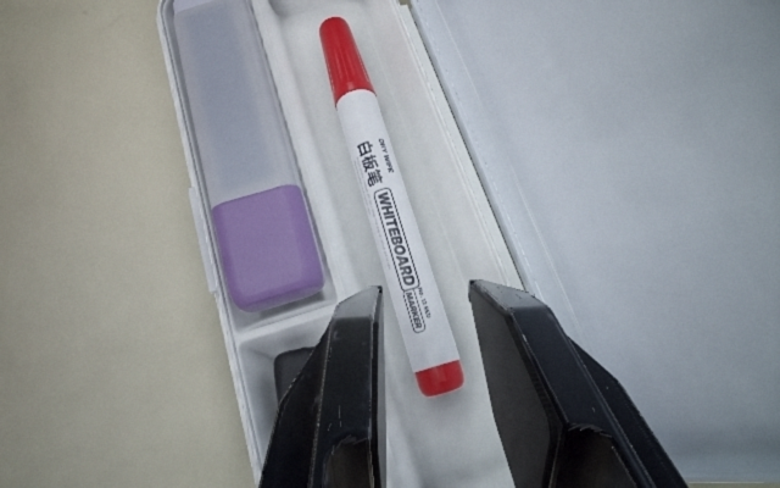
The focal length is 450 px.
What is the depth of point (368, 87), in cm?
15.6
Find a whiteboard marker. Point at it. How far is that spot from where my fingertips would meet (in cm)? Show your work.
Where the fingertips would meet: at (425, 291), depth ~ 11.0 cm
Whiteboard marker: at (388, 201), depth ~ 14.1 cm
Ahead = object depth - fingertip depth = 14.1 - 11.0 = 3.1 cm
Right of the fingertips ~ -0.9 cm
Down from the fingertips ~ -2.5 cm
Distance = sqrt(ahead**2 + right**2 + down**2) = sqrt(3.1**2 + (-0.9)**2 + (-2.5)**2) = 4.1 cm
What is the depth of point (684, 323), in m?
0.11
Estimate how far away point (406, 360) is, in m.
0.14
